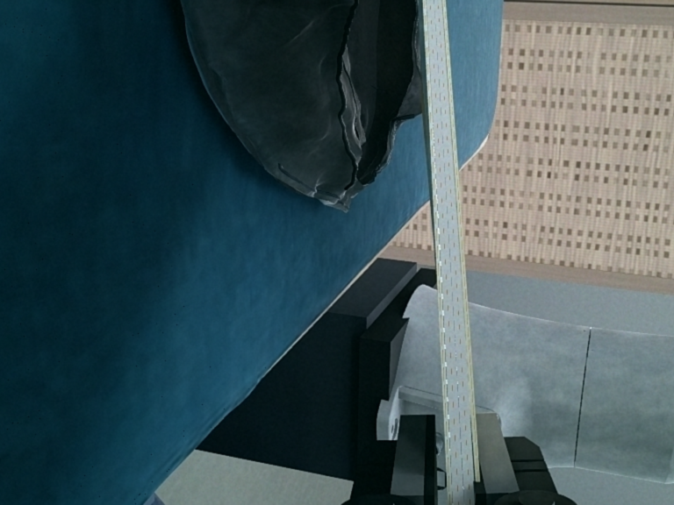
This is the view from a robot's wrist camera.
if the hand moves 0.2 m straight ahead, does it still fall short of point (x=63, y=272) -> no
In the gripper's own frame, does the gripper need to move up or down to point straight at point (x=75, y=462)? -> down
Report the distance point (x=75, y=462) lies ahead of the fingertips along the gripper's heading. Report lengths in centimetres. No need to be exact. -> 11 cm
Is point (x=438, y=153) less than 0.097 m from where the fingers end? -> yes
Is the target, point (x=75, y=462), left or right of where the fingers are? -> left
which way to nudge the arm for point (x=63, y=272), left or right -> left
